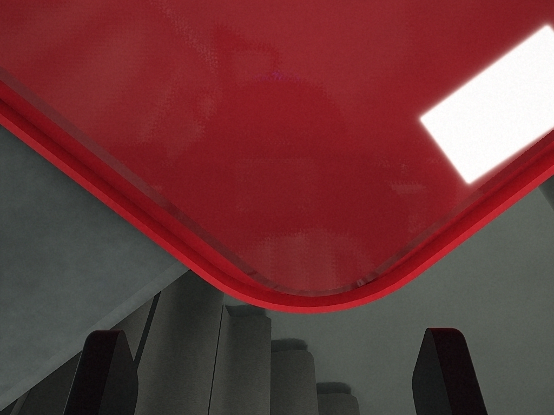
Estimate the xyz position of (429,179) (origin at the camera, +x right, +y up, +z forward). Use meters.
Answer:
(0.032, 0.006, 0.117)

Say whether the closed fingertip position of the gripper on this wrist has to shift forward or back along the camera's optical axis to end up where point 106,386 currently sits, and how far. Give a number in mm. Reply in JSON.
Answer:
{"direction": "back", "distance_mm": 19}

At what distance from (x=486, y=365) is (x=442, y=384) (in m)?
1.190

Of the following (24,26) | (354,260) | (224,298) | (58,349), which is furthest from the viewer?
(224,298)

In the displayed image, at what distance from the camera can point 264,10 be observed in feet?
0.334

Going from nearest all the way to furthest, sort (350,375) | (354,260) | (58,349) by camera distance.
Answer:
(354,260) < (58,349) < (350,375)

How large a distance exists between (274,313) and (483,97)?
3.377ft

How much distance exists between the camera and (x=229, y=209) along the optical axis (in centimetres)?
12.1

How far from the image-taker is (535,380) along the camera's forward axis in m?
1.196

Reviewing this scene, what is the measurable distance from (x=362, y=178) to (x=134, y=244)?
0.231 feet

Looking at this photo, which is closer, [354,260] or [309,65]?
[309,65]

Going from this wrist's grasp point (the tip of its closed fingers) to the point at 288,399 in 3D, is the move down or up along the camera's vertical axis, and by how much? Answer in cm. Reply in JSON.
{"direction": "down", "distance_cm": 31.3}

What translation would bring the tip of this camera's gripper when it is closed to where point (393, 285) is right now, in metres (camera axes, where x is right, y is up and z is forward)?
(0.032, 0.005, 0.037)

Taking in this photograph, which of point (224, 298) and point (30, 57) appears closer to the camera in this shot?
point (30, 57)

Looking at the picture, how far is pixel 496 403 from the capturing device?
1.227 metres

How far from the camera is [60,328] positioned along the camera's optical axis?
0.170 metres

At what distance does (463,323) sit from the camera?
1124 millimetres

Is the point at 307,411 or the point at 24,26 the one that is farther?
the point at 307,411

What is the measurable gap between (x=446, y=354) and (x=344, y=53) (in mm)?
58

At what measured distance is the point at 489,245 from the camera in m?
1.038

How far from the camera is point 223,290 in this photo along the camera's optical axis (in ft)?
0.504

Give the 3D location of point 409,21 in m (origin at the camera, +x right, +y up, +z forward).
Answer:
(0.024, 0.034, 0.103)

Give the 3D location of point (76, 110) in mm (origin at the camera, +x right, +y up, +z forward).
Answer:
(-39, 19, 111)

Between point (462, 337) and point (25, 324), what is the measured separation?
0.420 ft

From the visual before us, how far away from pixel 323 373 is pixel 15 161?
111.6 cm

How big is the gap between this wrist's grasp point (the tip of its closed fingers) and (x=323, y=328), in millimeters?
1040

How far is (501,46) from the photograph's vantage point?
0.105 metres
